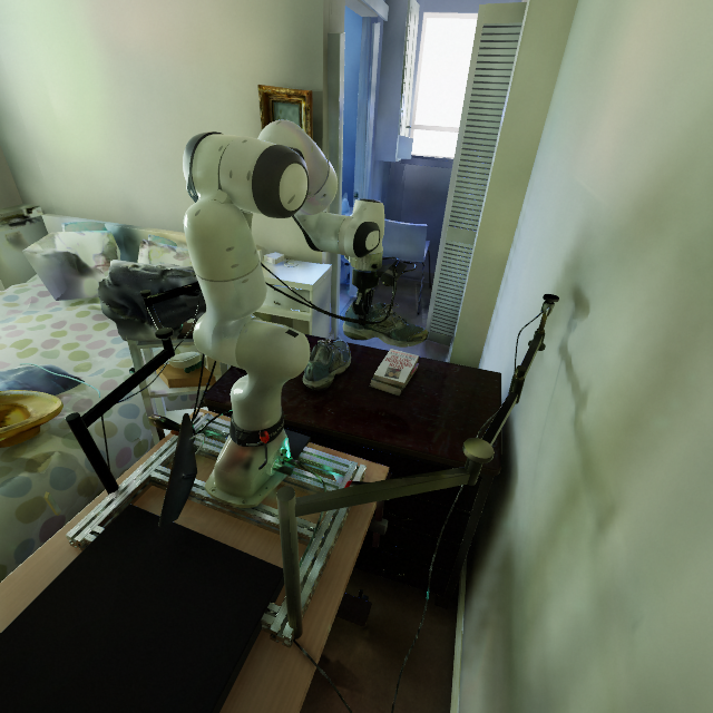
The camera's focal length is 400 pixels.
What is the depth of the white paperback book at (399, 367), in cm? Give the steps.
Physical size ≈ 10.9 cm
Endpoints: (381, 363), (412, 371)
Apparent size = sqrt((412 - 381)^2 + (371 - 363)^2) = 32 px
Distance = focal length * physical size / apparent size = 400 * 10.9 / 32 = 136.2 cm
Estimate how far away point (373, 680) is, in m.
1.284
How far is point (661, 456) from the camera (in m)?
0.441
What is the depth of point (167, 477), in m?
0.942
